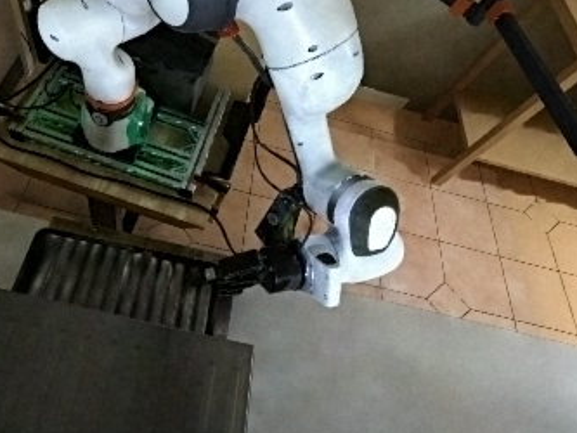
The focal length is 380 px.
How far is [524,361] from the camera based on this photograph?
3.055 ft

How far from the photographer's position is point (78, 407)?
13.76 inches

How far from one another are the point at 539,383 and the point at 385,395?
350 mm

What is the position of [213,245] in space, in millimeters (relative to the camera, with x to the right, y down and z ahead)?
(-390, 141, 1795)

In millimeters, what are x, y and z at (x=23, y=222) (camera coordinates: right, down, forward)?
(-522, 13, 639)

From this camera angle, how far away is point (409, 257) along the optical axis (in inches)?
86.87

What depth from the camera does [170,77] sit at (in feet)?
3.13

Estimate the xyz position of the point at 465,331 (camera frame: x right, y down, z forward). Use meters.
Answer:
(0.342, 0.244, 0.912)

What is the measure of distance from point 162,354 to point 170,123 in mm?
802

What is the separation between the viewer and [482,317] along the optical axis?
86.04 inches

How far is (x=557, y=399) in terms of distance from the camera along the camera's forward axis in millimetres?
915

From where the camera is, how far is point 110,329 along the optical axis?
0.40 m

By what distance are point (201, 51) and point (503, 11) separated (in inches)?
24.78

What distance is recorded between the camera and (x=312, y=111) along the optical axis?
0.50 m

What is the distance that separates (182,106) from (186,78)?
0.341 ft

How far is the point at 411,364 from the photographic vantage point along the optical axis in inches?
32.42
